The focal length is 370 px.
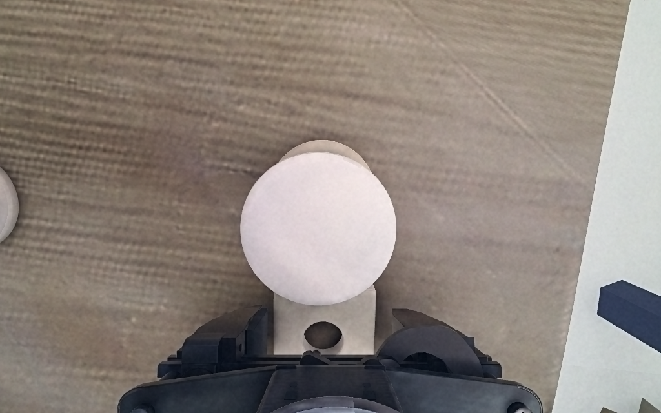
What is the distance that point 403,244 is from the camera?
16.4 centimetres

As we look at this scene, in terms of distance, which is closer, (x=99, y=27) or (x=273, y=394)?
(x=273, y=394)

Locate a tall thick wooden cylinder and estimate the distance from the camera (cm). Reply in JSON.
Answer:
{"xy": [340, 221], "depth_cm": 6.8}

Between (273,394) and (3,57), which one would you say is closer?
(273,394)

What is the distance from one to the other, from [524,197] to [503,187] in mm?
10

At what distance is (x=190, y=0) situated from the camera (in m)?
0.148

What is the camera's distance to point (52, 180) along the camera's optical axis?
0.158 m

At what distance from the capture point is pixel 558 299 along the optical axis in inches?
6.63

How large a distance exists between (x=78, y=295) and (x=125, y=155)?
0.219ft

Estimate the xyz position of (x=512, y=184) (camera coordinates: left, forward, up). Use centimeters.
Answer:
(-7.8, 16.0, 0.9)

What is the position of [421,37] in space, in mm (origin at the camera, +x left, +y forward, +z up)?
(-37, 151, 69)

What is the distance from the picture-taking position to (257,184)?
68 millimetres

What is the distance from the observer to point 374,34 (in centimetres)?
15.1

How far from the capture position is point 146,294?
0.543ft

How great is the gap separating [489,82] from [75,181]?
179 mm

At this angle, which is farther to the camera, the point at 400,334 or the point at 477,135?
the point at 477,135

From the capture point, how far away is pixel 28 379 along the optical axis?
0.171 metres

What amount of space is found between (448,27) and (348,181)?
116 millimetres
